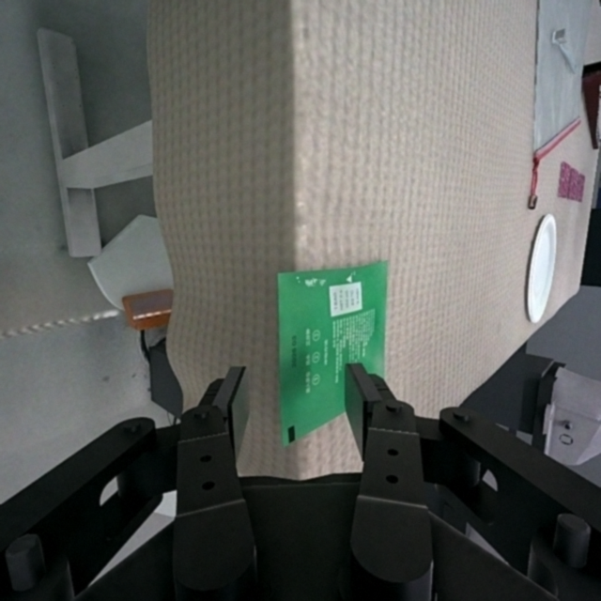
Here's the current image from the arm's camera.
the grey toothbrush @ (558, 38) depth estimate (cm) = 44
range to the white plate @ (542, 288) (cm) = 61
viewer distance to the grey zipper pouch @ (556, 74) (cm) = 49
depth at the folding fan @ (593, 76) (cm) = 63
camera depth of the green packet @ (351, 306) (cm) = 20
